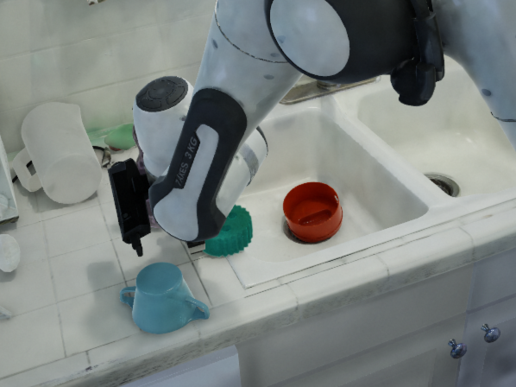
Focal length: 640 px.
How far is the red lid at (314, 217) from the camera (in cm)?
145.4
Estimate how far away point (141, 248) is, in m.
0.879
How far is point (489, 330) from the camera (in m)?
1.164
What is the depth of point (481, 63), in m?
0.418
